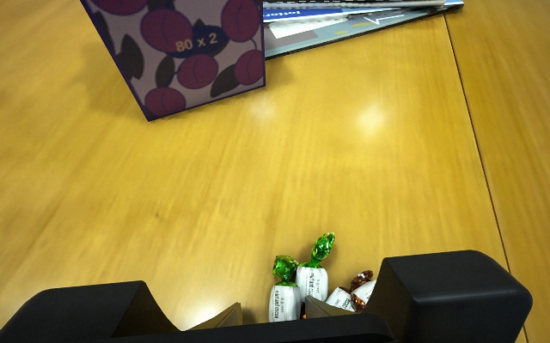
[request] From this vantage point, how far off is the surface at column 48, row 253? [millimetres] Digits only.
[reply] 177
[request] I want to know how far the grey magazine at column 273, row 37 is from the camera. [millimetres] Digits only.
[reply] 302
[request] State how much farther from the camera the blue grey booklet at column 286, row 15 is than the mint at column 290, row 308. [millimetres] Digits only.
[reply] 169
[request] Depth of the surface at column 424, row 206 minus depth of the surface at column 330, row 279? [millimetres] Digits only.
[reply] 27
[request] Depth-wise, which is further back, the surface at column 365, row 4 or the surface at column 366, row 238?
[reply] surface at column 365, row 4
